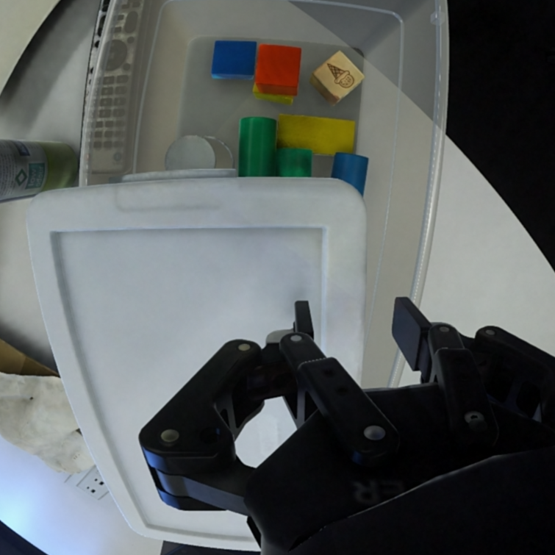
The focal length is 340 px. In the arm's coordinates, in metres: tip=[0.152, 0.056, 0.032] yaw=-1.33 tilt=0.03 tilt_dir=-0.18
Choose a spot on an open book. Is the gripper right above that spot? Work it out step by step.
Open book: pixel (5, 9)
Going straight down, the gripper lands at: (347, 307)
Offset right in the picture ≈ -0.308 m
Offset up in the picture ≈ 0.254 m
Picture right, in the arm's axes = (cos(yaw), sin(yaw)) = (cos(-1.33), sin(-1.33)) = (0.238, -0.971)
Picture up, in the arm's axes = (-sin(yaw), cos(yaw)) = (0.971, 0.238)
Move = offset right · picture right + offset up · picture up = -0.308 · (0.238, -0.971) + 0.254 · (0.971, 0.238) = (0.173, 0.360) m
Target = tip + move = (0.152, 0.056) + (0.173, 0.360) = (0.325, 0.416) m
Distance to move = √(0.173² + 0.360²) = 0.399 m
Lined up (within 0.02 m)? 0.399 ≥ 0.02, so no
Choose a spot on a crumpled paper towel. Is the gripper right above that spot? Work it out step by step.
Crumpled paper towel: pixel (43, 433)
Going straight down, the gripper lands at: (347, 307)
Offset right in the picture ≈ -0.294 m
Offset up in the picture ≈ -0.183 m
Picture right, in the arm's axes = (cos(yaw), sin(yaw)) = (cos(-1.33), sin(-1.33)) = (0.238, -0.971)
Picture up, in the arm's axes = (-sin(yaw), cos(yaw)) = (0.971, 0.238)
Move = offset right · picture right + offset up · picture up = -0.294 · (0.238, -0.971) + (-0.183) · (0.971, 0.238) = (-0.248, 0.242) m
Target = tip + move = (0.152, 0.056) + (-0.248, 0.242) = (-0.096, 0.298) m
Distance to move = √((-0.248)² + 0.242²) = 0.347 m
Lined up (within 0.02 m)? 0.347 ≥ 0.02, so no
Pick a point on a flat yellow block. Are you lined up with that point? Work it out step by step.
Flat yellow block: pixel (329, 134)
Going straight down, the gripper lands at: (347, 307)
Offset right in the picture ≈ 0.003 m
Offset up in the picture ≈ 0.100 m
Picture right, in the arm's axes = (cos(yaw), sin(yaw)) = (cos(-1.33), sin(-1.33)) = (0.238, -0.971)
Picture up, in the arm's axes = (-sin(yaw), cos(yaw)) = (0.971, 0.238)
Move = offset right · picture right + offset up · picture up = 0.003 · (0.238, -0.971) + 0.100 · (0.971, 0.238) = (0.098, 0.021) m
Target = tip + move = (0.152, 0.056) + (0.098, 0.021) = (0.250, 0.077) m
Distance to move = √(0.098² + 0.021²) = 0.100 m
Lined up (within 0.02 m)? 0.100 ≥ 0.02, so no
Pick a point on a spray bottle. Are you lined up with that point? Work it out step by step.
Spray bottle: pixel (6, 166)
Going straight down, the gripper lands at: (347, 307)
Offset right in the picture ≈ -0.226 m
Offset up in the picture ≈ 0.085 m
Picture right, in the arm's axes = (cos(yaw), sin(yaw)) = (cos(-1.33), sin(-1.33)) = (0.238, -0.971)
Picture up, in the arm's axes = (-sin(yaw), cos(yaw)) = (0.971, 0.238)
Move = offset right · picture right + offset up · picture up = -0.226 · (0.238, -0.971) + 0.085 · (0.971, 0.238) = (0.029, 0.240) m
Target = tip + move = (0.152, 0.056) + (0.029, 0.240) = (0.181, 0.296) m
Distance to move = √(0.029² + 0.240²) = 0.242 m
Lined up (within 0.02 m)? 0.242 ≥ 0.02, so no
